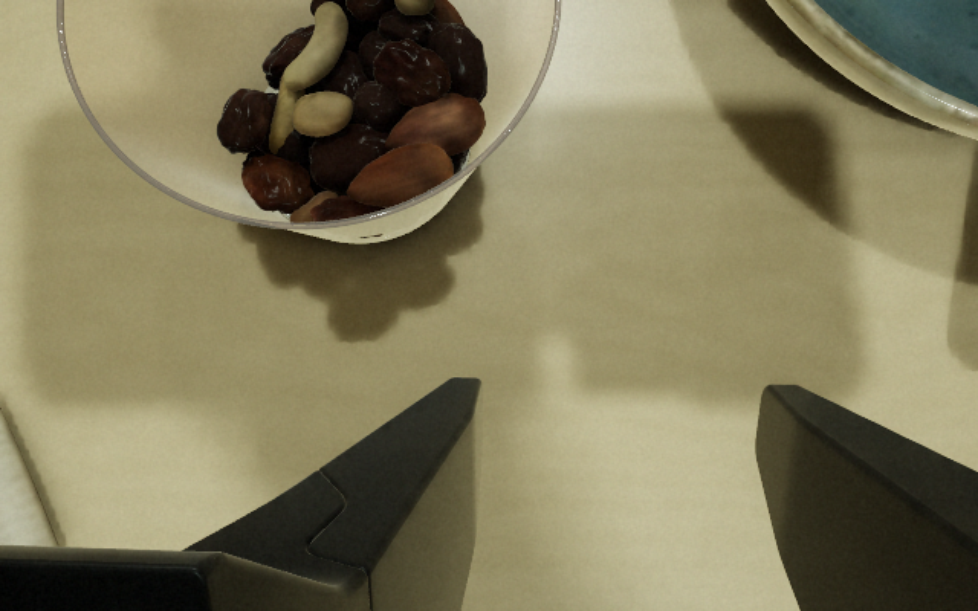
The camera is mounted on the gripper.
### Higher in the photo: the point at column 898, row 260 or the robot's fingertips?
The point at column 898, row 260.

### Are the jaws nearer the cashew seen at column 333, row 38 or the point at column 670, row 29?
The cashew seen at column 333, row 38.

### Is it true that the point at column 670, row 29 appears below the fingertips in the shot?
No.

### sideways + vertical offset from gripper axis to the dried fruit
Left by 1.6 inches, up by 1.5 inches.

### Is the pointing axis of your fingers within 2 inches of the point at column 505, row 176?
Yes.

